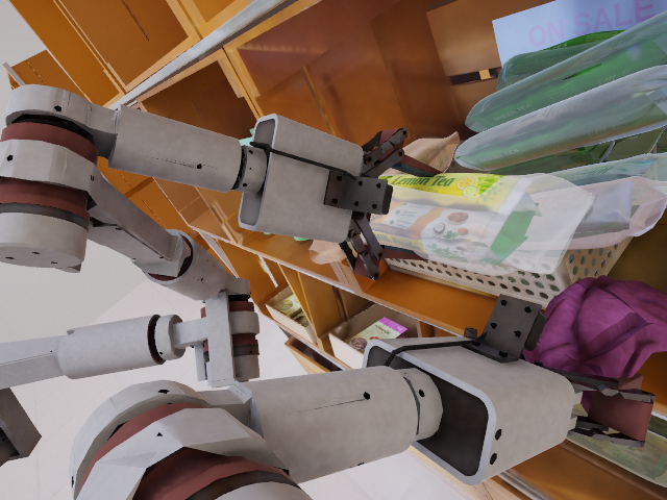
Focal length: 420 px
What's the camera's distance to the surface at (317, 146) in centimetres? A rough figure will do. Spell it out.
Thirty-two centimetres.

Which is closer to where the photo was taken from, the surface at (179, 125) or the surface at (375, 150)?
The surface at (179, 125).

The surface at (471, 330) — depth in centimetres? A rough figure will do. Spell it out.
Thirty-three centimetres.

